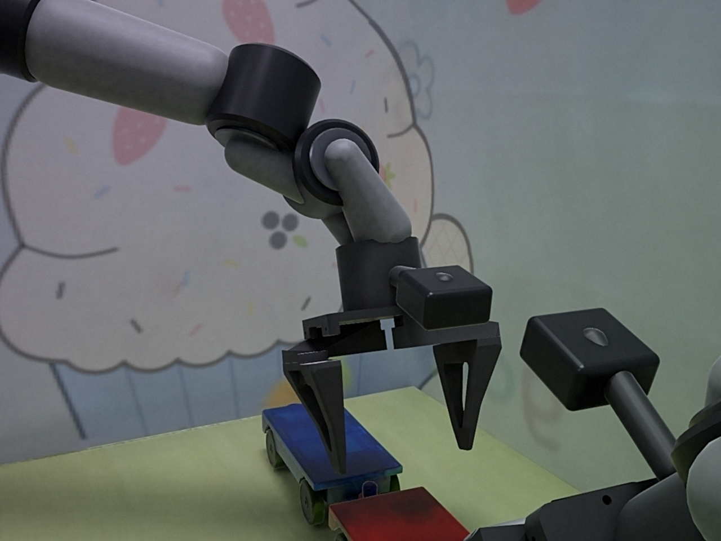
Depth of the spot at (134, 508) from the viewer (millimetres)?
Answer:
622 mm.
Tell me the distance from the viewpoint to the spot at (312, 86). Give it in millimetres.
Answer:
500 mm.
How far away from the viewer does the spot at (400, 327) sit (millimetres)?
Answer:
491 mm.
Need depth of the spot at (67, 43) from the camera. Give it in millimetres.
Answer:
478 mm.
